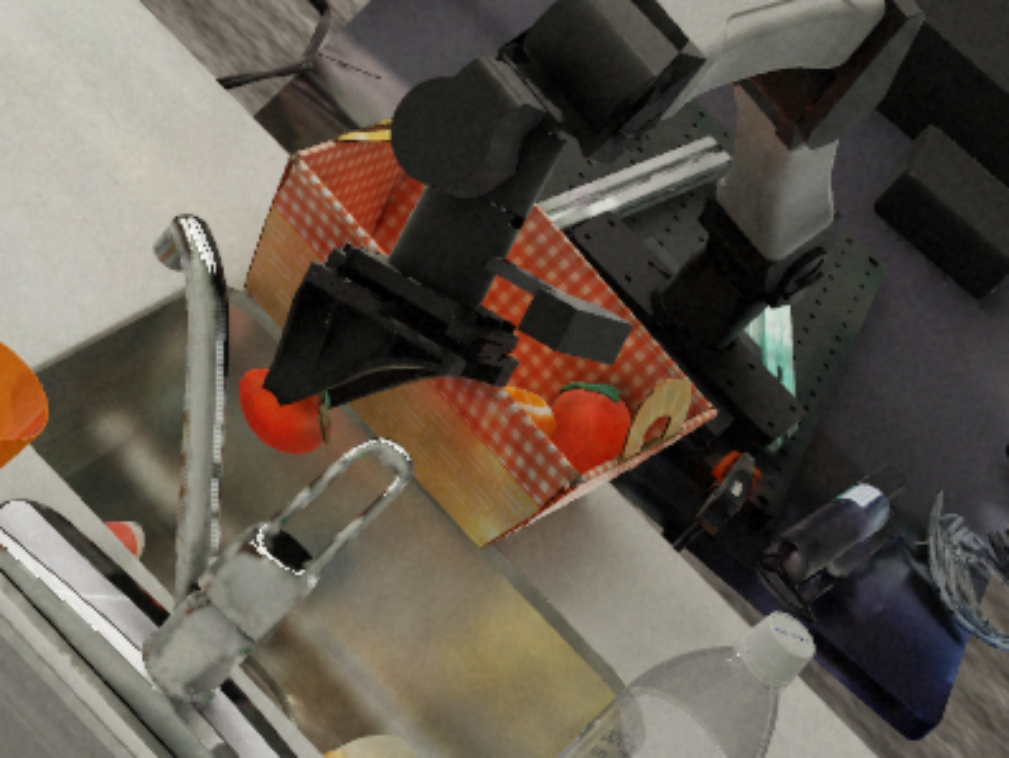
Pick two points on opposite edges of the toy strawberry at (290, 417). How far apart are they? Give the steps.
Physical span ≈ 5.3 cm
Edges: (239, 397), (329, 432)
Span in the image = sqrt((329 - 239)^2 + (432 - 397)^2) = 97 px
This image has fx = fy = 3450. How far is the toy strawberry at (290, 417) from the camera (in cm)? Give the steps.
Distance = focal length * physical span / span in the image = 3450 * 5.3 / 97 = 188.5 cm
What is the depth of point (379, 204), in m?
2.15
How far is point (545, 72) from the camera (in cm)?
185.0
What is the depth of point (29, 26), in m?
2.13
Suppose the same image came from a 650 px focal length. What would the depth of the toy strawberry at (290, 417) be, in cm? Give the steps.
Distance = focal length * physical span / span in the image = 650 * 5.3 / 97 = 35.5 cm
